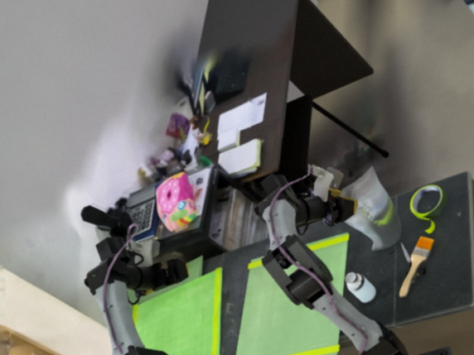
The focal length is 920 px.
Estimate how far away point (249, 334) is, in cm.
250.2
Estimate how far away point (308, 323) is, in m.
2.386
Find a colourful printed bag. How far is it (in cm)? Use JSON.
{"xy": [168, 195], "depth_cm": 287.3}
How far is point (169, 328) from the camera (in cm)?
272.5
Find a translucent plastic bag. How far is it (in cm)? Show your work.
Position in the image: (379, 210)
Opposite edges: (348, 224), (391, 200)
Span in the image = √((391 - 348)² + (224 - 200)²) = 49 px
True span ≈ 12.8 cm
Distance = focal length × true span / span in the image = 920 × 12.8 / 49 = 240.3 cm
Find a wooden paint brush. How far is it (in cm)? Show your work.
Position in the image: (418, 251)
Opposite edges: (399, 296), (428, 238)
Span in the image = √((428 - 399)² + (296 - 238)²) = 65 px
True span ≈ 16.1 cm
Distance = focal length × true span / span in the image = 920 × 16.1 / 65 = 227.9 cm
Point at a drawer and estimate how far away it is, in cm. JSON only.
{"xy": [237, 229], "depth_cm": 296.0}
